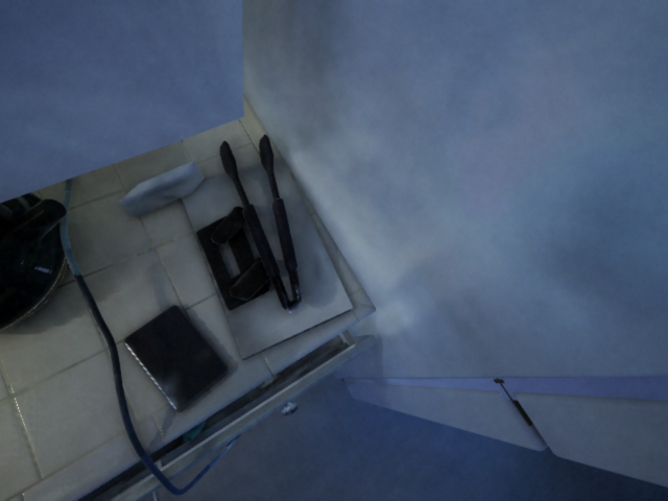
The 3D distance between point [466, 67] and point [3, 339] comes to 0.623 m.
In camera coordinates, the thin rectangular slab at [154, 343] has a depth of 0.477 m.
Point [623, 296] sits 0.181 m from the camera.
